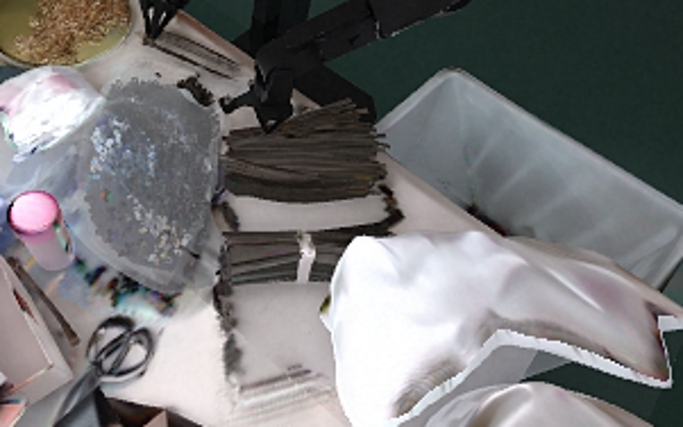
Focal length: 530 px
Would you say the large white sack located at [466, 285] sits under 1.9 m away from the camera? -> yes
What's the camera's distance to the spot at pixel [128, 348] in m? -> Around 0.836 m.
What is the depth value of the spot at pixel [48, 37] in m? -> The camera is 1.128 m from the spot at pixel [48, 37].
